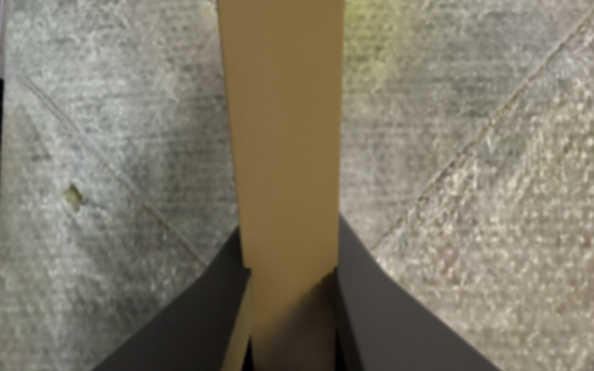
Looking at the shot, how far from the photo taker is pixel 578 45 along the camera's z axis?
1.545 feet

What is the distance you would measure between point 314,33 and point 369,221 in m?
0.407

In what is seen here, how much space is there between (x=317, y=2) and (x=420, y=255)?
1.362 ft

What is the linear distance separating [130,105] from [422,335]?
0.465 m

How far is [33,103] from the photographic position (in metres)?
0.496

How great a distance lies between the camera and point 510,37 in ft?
1.561

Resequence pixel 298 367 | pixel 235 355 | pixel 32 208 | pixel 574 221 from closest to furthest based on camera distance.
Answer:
pixel 235 355 < pixel 298 367 < pixel 574 221 < pixel 32 208

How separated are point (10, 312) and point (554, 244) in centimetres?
46.0

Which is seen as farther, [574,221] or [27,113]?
[27,113]

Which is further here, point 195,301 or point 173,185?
point 173,185

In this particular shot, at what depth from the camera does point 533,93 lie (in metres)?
0.468

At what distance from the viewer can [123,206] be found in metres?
0.478

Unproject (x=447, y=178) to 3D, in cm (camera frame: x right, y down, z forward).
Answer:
(12.5, -0.6, 46.3)

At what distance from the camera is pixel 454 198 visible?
46.1cm

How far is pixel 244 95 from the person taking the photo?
2.64 inches

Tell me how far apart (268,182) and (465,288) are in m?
0.410

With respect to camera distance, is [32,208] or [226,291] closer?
[226,291]

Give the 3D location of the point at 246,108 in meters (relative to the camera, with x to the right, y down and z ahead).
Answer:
(-0.006, -0.010, 0.068)

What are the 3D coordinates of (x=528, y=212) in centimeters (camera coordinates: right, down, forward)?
(18.9, 2.2, 45.5)

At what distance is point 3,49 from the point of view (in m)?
1.226

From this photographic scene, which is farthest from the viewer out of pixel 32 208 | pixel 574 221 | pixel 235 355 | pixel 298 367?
pixel 32 208

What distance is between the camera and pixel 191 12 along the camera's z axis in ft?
1.638

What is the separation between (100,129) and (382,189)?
0.255 meters
